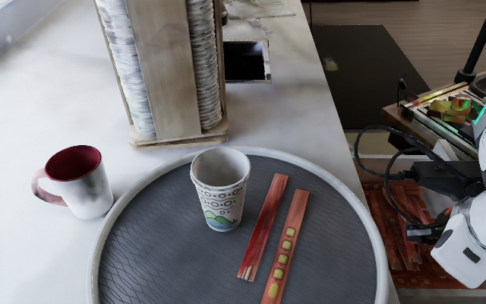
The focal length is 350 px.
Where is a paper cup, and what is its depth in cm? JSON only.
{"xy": [219, 173], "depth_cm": 56.5}
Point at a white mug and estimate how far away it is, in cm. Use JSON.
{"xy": [87, 178], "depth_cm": 55.2}
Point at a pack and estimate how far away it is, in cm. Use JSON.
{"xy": [275, 190], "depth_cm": 62.4}
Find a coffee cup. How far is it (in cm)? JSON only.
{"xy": [220, 210], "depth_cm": 51.7}
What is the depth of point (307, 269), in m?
0.513
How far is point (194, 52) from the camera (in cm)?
62.9
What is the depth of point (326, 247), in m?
0.541
